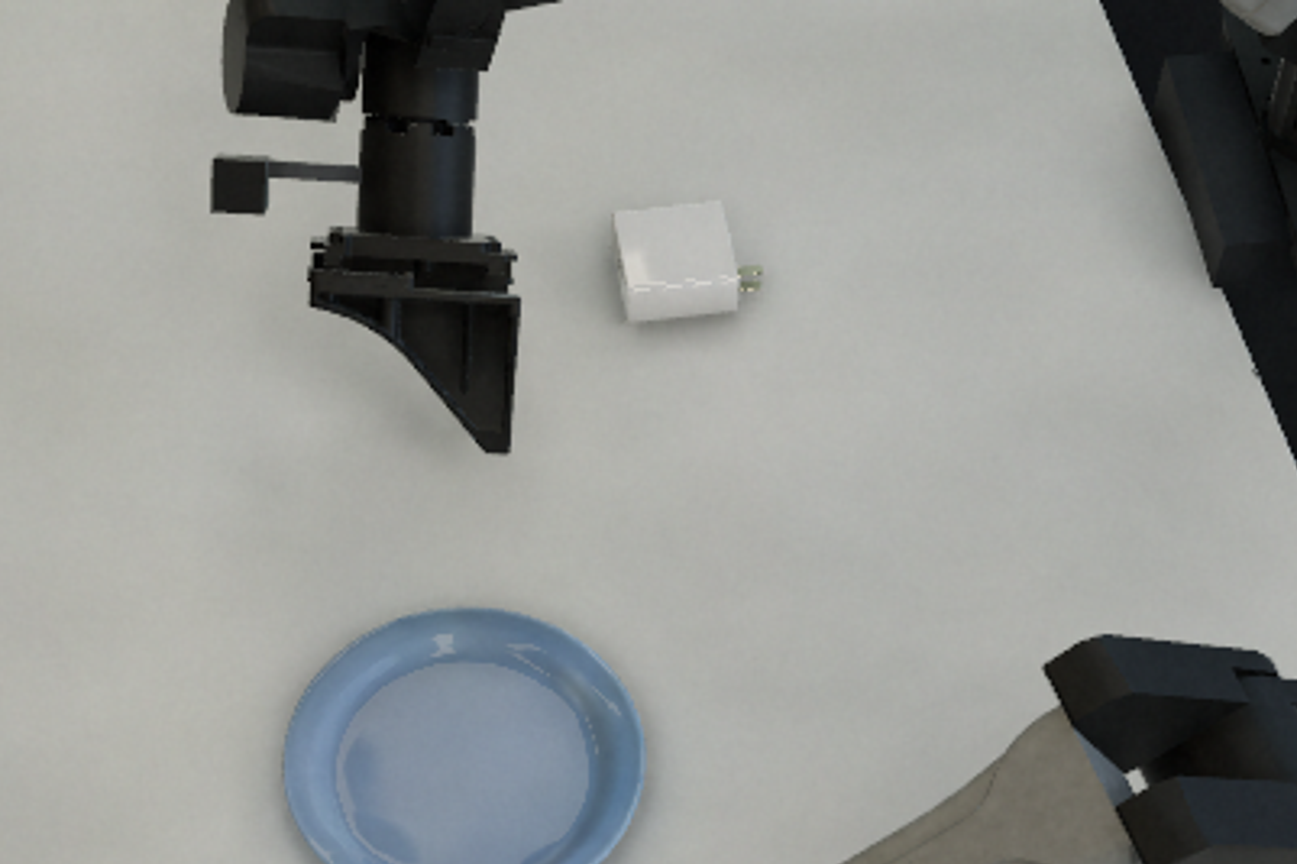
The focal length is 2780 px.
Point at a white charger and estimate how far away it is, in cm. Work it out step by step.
Position in the image: (693, 273)
Edges: (618, 268), (734, 255)
Span in the image = √((734 - 618)² + (268 - 255)²) = 117 px
Real span ≈ 6.3 cm
Distance = focal length · real span / span in the image = 2780 · 6.3 / 117 = 149.7 cm
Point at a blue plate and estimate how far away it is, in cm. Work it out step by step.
Position in the image: (380, 768)
Edges: (282, 763), (646, 763)
Span in the image = 646 - 282 = 364 px
Real span ≈ 17.6 cm
Distance = focal length · real span / span in the image = 2780 · 17.6 / 364 = 134.4 cm
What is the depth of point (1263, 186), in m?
1.52
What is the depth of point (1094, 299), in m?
1.52
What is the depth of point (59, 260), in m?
1.52
